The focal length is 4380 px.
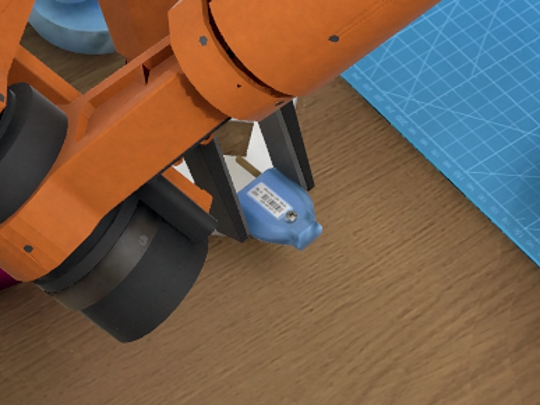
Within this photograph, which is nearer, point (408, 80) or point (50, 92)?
point (50, 92)

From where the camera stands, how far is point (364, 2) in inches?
66.68

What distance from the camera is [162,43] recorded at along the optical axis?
1781mm

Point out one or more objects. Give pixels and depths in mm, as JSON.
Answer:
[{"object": "blue plug", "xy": [272, 207], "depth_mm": 2187}]

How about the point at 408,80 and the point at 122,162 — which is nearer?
the point at 122,162

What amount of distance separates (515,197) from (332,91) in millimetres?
126

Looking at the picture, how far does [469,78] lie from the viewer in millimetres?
2362

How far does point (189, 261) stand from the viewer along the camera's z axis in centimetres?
182.4

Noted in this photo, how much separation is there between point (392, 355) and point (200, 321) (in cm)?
10.2

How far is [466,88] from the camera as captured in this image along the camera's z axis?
235.8 centimetres

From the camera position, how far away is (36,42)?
7.874 ft

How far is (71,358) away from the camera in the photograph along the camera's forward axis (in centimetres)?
225.6

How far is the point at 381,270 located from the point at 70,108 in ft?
1.620

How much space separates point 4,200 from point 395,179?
22.15 inches

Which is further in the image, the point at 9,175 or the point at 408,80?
the point at 408,80

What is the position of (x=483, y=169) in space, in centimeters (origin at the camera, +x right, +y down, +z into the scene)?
(11.3, -1.7, 232.0)

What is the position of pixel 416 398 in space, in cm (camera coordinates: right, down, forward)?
(7.4, 10.0, 222.6)

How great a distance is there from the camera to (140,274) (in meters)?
1.813
